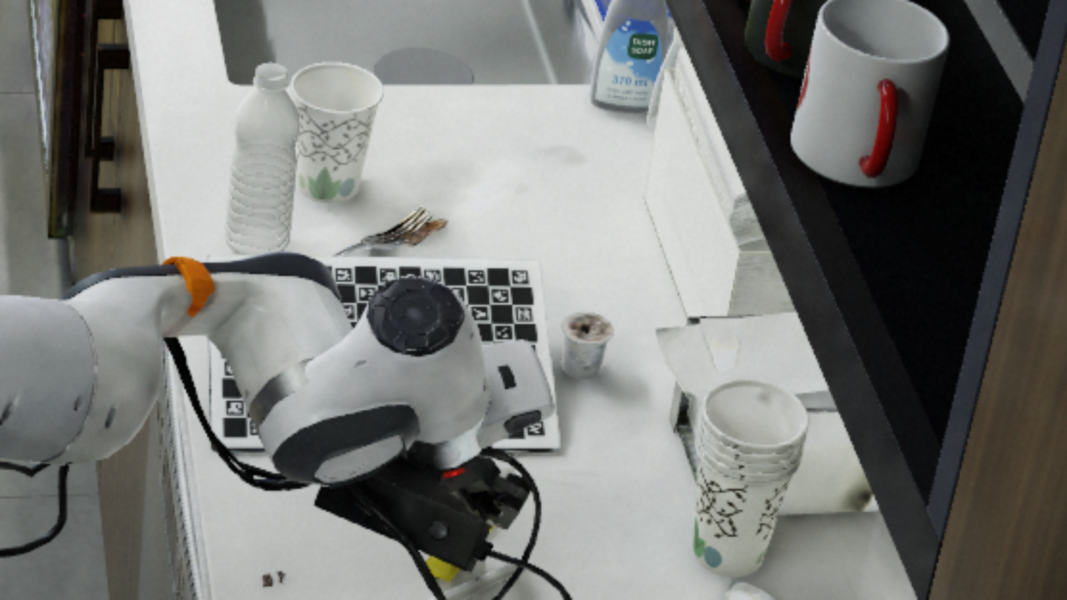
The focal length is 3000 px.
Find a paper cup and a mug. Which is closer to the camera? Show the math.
Paper cup: pixel (327, 133), depth ≈ 283.1 cm
Mug: pixel (847, 137), depth ≈ 182.7 cm
Comparison: 182.7 < 283.1
Closer: mug
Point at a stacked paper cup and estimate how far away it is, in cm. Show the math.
Pixel: (760, 432)
Endpoints: (704, 416), (807, 416)
Size in pixels = 807 − 704 = 103 px
Physical size ≈ 8.5 cm
Distance from the camera = focal length × physical size ÷ size in pixels = 3000 × 8.5 ÷ 103 = 247.6 cm
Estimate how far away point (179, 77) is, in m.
3.034
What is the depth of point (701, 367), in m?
2.558
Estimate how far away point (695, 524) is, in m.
2.507
